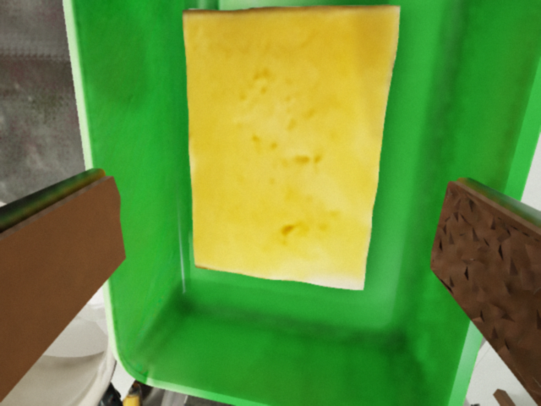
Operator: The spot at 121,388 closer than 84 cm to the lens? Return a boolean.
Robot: true
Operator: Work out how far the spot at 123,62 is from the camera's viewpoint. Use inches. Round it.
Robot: approximately 5 in
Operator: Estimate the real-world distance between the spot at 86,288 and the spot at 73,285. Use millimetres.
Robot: approximately 5 mm
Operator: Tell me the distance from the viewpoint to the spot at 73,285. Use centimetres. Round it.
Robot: approximately 7 cm
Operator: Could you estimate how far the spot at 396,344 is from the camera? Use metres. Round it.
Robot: approximately 0.17 m
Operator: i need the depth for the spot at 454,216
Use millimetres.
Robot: approximately 79 mm
